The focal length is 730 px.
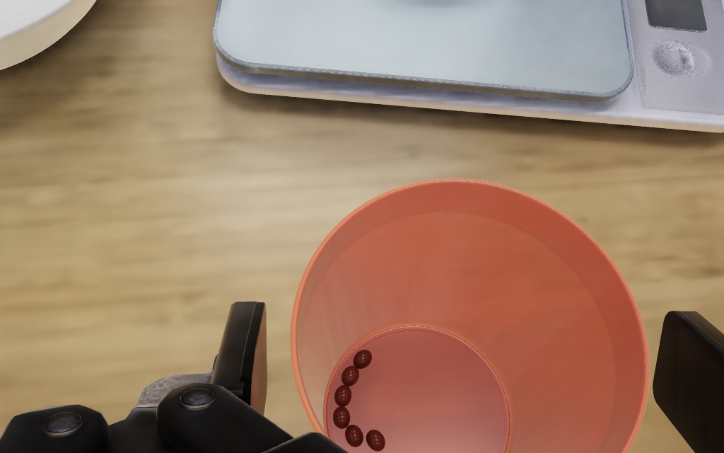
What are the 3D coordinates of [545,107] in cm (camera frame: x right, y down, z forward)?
(6.5, -4.2, 26.1)

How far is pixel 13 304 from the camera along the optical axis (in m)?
0.232

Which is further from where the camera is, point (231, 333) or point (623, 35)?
point (623, 35)

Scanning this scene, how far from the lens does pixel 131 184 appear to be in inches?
9.98

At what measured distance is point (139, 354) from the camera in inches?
8.97

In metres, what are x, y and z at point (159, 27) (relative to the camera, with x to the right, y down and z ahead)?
(-0.079, -0.077, 0.284)

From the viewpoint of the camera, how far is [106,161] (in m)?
0.257

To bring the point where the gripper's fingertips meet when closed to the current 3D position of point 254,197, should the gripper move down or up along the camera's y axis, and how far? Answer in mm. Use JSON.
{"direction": "up", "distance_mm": 32}

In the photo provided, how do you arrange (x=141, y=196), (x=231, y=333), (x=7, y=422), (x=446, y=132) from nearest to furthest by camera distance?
(x=231, y=333)
(x=7, y=422)
(x=141, y=196)
(x=446, y=132)

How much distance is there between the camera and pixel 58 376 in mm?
223

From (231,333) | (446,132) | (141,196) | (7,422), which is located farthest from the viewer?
(446,132)

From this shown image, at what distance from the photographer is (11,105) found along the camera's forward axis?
264 millimetres

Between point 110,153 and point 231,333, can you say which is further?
point 110,153

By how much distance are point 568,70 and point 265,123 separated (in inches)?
4.33

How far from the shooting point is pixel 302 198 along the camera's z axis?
0.256 metres

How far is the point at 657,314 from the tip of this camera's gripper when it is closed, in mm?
110

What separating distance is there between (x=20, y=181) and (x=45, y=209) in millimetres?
15

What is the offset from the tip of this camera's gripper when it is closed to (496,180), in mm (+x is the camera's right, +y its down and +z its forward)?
(27, -39, 94)

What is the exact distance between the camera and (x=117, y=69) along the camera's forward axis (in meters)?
0.274

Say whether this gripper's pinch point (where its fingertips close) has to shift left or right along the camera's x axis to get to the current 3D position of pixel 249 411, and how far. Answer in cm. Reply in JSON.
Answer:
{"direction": "left", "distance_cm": 3.8}

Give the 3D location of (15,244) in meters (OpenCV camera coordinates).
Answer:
(-0.114, 0.006, 0.241)

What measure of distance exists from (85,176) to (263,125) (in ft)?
0.212

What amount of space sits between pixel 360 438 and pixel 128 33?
0.578 ft

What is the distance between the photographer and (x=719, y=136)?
28.3cm

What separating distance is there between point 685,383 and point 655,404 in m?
0.093

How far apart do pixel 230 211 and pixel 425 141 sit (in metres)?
0.076

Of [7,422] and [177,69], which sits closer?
[7,422]
